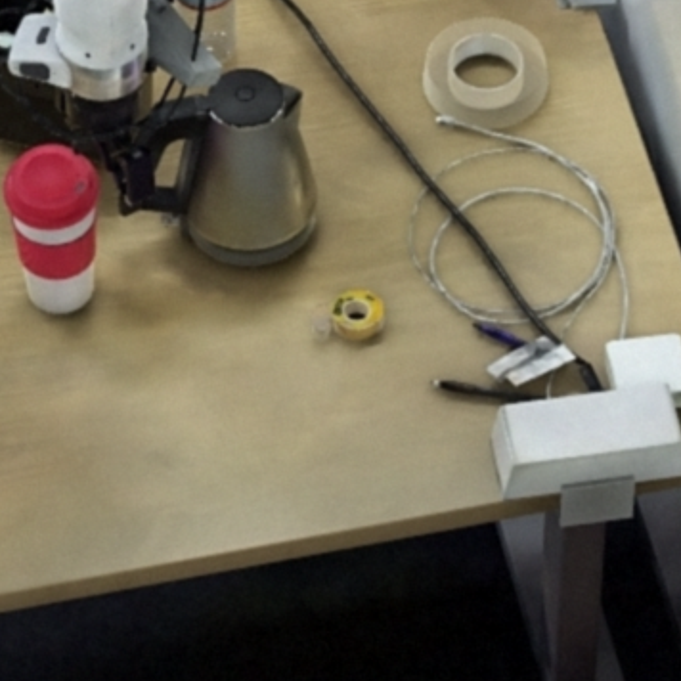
[request] What is the depth value of the small tape dispenser near 329,312? Give it in centimeters. Format: JSON
[reply] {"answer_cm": 445}
[request] Camera distance of the point at 182,561? Give it in centimeters. Format: JSON
[reply] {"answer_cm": 429}
[request] Give me the range from the camera to the red lidded cup near 43,178. Give it in centimeters. Format: JSON
[reply] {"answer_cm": 436}
[request] depth of the white box near 593,440
Give it in centimeters. Format: JSON
[reply] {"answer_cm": 430}
[request] 200 cm: is the point at 576,555 farther than that from the camera? Format: JSON
[reply] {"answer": true}
